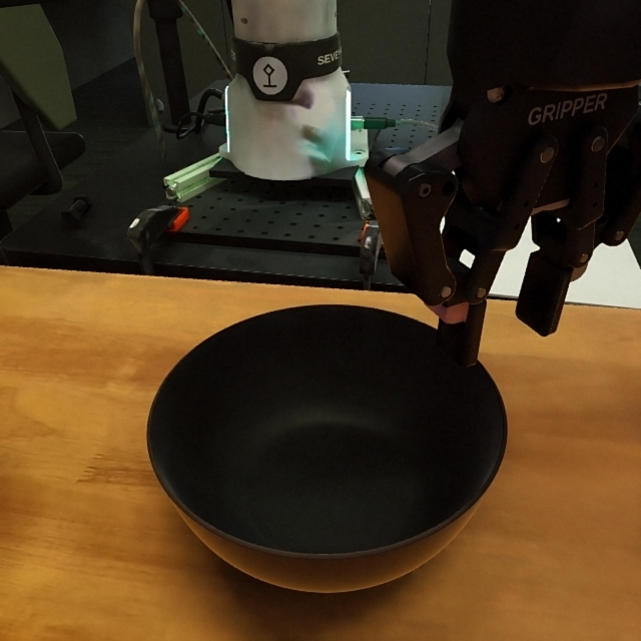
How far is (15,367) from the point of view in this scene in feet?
1.392

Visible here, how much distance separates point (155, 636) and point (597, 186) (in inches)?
10.46

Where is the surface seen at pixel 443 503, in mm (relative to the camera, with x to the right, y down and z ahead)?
(62, 93, 302)

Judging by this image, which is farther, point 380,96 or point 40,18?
point 40,18

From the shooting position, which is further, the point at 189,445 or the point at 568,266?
the point at 189,445

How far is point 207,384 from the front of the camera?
0.337m

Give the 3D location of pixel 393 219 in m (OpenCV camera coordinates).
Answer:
(0.026, -0.036, 0.212)

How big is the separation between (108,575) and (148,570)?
19mm

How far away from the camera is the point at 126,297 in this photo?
0.495 metres

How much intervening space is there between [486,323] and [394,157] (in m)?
0.273

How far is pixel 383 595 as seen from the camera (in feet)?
0.910

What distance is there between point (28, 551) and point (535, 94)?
1.015 feet

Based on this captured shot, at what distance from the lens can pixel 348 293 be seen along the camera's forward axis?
49.0 cm

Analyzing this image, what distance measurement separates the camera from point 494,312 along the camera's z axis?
46.2cm

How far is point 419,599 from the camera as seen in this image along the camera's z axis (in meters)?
0.275

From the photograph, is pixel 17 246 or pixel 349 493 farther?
pixel 17 246

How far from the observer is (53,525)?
0.314m

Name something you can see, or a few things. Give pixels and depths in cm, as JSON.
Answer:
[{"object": "black bowl", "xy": [259, 466], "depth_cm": 33.8}, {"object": "bolt", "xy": [81, 202], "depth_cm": 69.1}]
